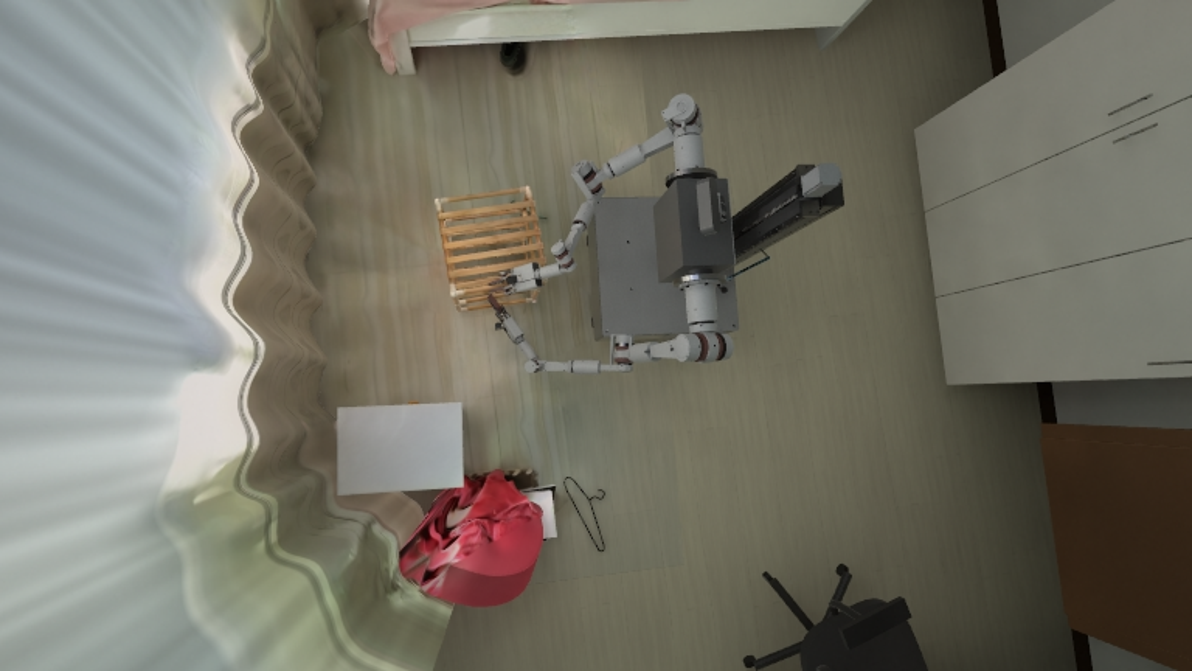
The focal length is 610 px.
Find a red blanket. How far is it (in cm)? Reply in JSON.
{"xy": [474, 558], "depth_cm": 221.3}
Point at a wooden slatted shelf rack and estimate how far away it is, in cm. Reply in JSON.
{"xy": [450, 261], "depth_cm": 208.3}
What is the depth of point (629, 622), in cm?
263.3
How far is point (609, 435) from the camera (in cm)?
270.3
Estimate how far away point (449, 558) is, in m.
2.222
